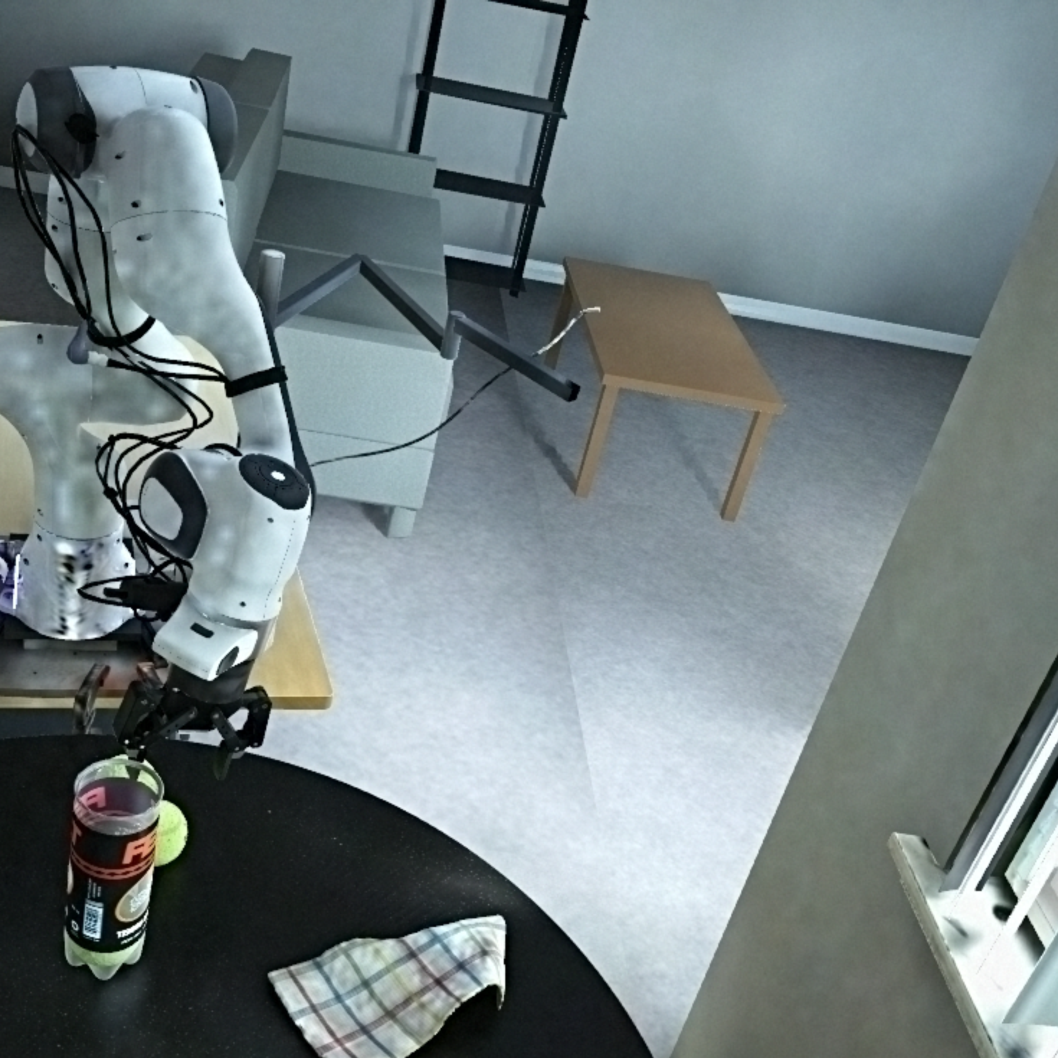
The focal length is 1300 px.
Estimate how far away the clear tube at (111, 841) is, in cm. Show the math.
True size ~ 21.0 cm
Endpoints: (94, 974), (122, 758)
Size in pixels = sqrt((122 - 94)**2 + (974 - 758)**2) = 218 px
Depth = focal length * true size / size in pixels = 1300 * 21.0 / 218 = 125.2 cm
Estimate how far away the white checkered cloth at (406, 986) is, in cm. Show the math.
True size ~ 22.1 cm
Endpoints: (302, 1030), (504, 947)
Size in pixels = sqrt((504 - 302)**2 + (1030 - 947)**2) = 218 px
Depth = focal length * true size / size in pixels = 1300 * 22.1 / 218 = 131.8 cm
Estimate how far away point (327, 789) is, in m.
1.507
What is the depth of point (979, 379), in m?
1.442
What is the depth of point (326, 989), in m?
1.251
